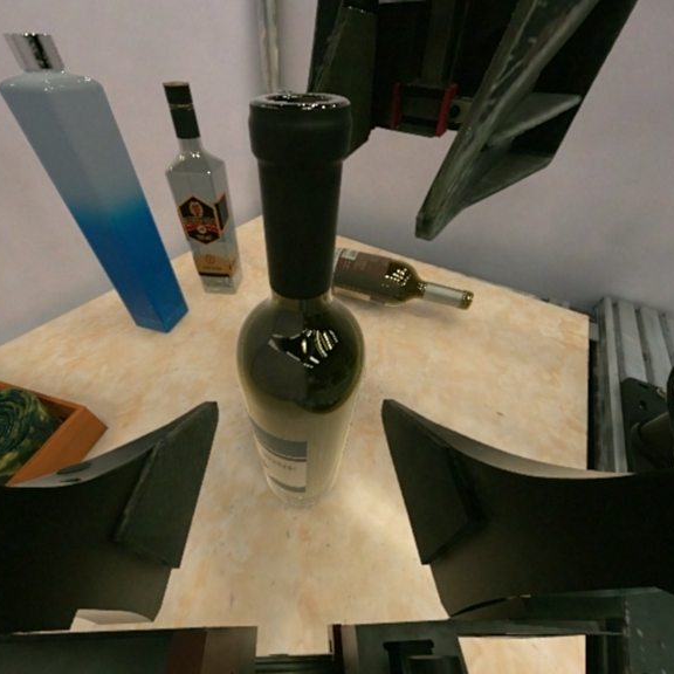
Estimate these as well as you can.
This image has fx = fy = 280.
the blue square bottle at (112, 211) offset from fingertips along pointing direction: 231 mm
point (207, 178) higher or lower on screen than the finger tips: Higher
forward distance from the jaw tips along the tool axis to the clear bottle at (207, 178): 318 mm
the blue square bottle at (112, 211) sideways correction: Left by 195 mm
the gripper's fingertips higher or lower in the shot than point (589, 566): Higher
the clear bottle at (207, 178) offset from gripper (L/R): Left by 111 mm
